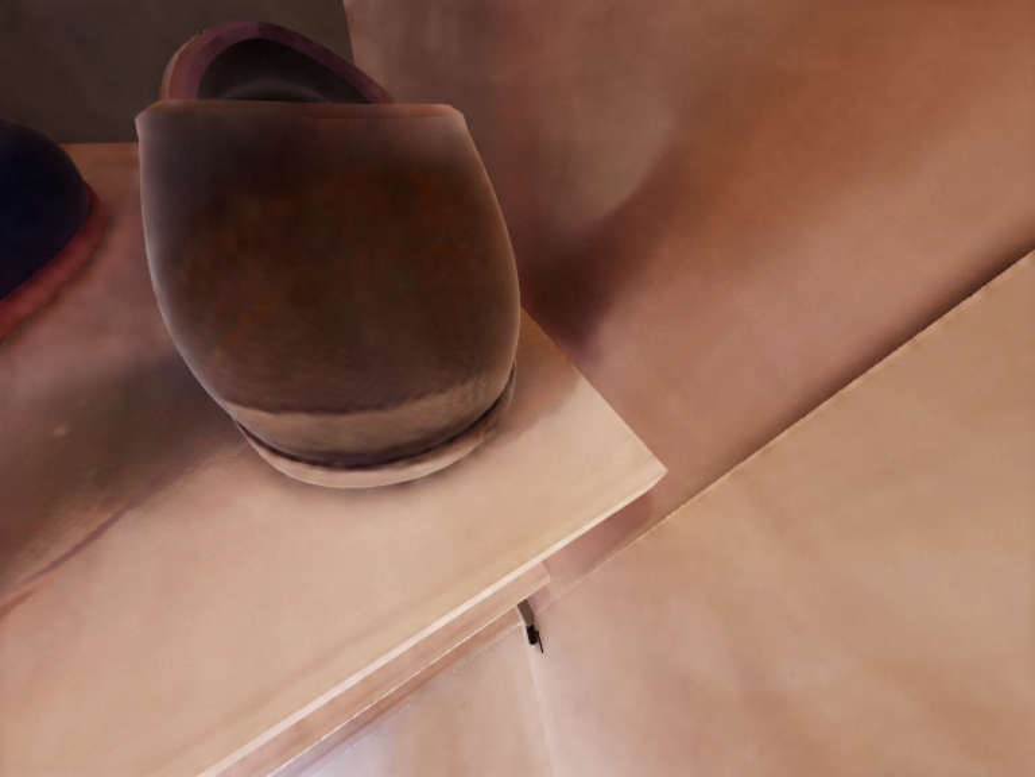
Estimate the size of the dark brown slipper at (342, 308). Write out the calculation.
Actual span ≈ 13.1 cm
Opposite edges: (271, 24), (386, 484)
Apparent span = √((386 - 271)² + (484 - 24)²) = 474 px
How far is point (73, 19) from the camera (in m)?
0.176
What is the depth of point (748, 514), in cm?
7.8
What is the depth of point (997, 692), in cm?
4.5
